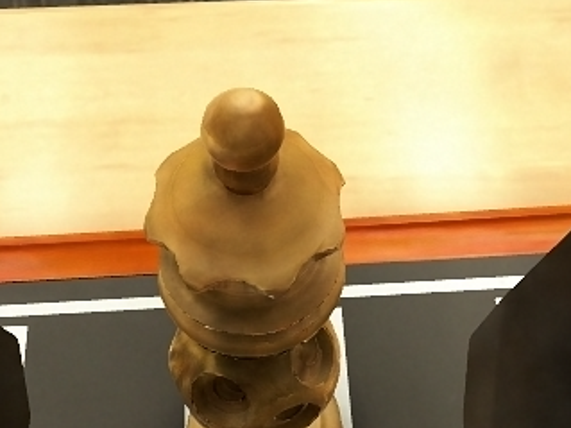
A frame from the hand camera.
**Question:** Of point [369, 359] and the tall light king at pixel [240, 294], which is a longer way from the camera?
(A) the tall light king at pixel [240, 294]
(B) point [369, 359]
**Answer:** (B)

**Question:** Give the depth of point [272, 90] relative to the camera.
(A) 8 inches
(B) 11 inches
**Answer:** (B)

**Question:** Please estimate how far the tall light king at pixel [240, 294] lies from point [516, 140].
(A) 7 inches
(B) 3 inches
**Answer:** (A)

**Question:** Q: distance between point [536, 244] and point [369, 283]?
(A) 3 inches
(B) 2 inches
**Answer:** (B)

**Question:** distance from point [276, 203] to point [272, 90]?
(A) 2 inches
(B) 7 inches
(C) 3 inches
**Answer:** (B)

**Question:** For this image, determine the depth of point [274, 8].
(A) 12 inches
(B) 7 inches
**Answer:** (A)

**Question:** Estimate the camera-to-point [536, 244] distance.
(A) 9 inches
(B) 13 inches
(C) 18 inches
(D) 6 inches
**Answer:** (A)

